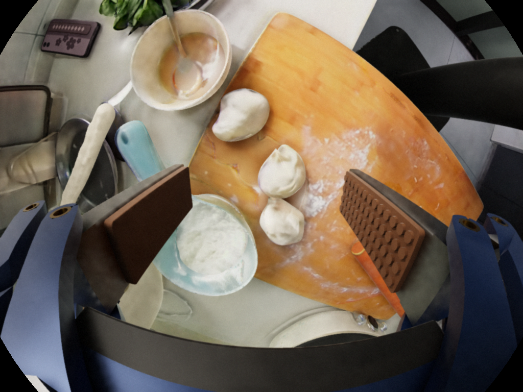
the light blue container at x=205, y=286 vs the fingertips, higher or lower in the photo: lower
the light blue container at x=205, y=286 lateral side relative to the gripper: left
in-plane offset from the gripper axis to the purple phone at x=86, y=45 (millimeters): 337 left; 217 up
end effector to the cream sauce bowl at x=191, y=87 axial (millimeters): 181
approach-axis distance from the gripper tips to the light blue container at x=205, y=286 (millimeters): 114
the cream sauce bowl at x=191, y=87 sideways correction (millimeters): 104 left
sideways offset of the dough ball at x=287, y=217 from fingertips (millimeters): 28 right
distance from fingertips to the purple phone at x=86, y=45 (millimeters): 443
